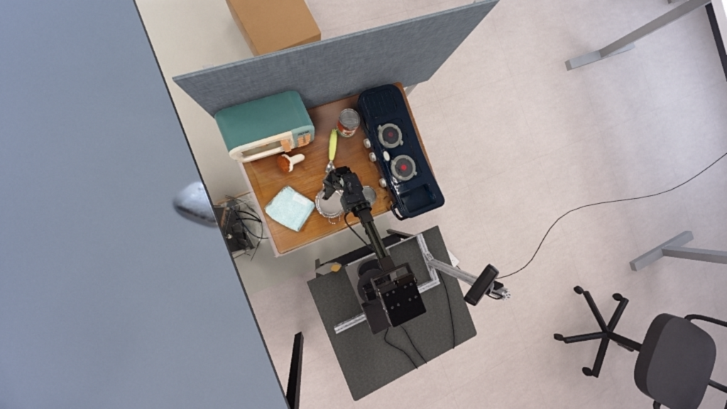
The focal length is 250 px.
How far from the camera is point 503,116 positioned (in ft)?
5.753

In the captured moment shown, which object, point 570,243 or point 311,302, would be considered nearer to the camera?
point 311,302

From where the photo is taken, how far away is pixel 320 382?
1476 millimetres

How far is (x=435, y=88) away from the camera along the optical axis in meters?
1.657

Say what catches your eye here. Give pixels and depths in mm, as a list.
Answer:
- dark blue toy stove (398, 150): 839 mm
- blue cloth (286, 213): 789 mm
- teal toy microwave (273, 123): 658 mm
- tomato sauce can (345, 127): 766 mm

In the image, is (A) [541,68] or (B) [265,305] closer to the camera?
(B) [265,305]

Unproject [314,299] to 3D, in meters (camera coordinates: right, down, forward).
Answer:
(-0.164, 0.320, 0.854)

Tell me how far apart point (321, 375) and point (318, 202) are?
120.7 cm

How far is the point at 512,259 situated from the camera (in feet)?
5.728

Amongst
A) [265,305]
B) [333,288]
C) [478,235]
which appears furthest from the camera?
[478,235]

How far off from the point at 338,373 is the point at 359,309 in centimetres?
89.4

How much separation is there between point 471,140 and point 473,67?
1.639 ft

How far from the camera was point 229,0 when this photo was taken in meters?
1.156

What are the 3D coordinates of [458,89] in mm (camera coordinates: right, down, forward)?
(633, -765, 1689)

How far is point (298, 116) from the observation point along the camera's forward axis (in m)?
0.672

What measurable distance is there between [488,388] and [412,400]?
539 millimetres

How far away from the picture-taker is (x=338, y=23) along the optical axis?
5.045ft

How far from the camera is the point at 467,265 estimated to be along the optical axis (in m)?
1.678
